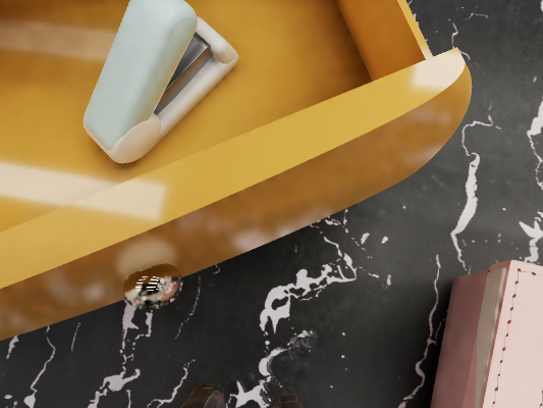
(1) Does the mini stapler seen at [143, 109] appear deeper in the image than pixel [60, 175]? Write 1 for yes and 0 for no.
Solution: 0
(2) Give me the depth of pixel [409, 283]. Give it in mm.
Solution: 289mm
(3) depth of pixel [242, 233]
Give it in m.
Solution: 0.171m
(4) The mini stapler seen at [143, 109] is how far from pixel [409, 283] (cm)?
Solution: 17.8cm
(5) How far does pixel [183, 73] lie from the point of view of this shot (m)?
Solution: 0.204m
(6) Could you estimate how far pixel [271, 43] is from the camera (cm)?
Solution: 22.1cm
